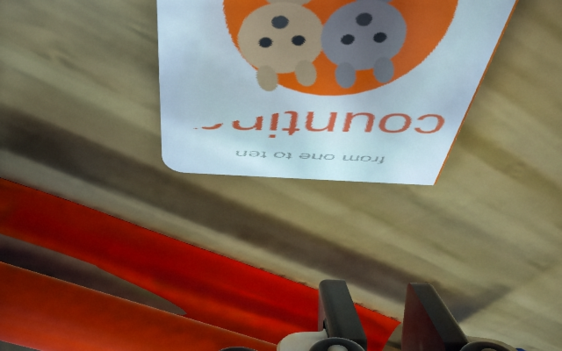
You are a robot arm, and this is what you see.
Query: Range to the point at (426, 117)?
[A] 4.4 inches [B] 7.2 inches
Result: B
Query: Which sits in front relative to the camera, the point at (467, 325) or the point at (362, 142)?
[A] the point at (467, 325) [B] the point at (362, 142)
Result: B
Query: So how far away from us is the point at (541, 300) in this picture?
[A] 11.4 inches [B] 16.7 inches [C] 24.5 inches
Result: A
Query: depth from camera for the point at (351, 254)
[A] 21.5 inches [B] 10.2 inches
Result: B
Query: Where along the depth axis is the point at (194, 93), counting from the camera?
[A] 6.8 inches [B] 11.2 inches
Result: A
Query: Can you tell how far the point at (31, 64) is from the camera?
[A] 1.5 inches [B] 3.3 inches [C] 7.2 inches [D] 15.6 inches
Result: C
